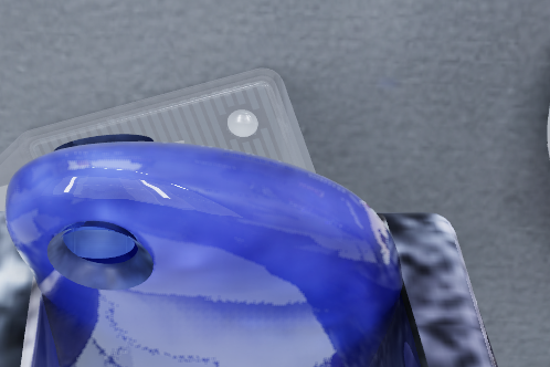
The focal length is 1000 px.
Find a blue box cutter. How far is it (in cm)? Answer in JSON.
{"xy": [199, 260], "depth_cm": 7.1}
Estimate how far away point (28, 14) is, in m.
0.279
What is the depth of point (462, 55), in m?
0.266
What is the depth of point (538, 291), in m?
0.291
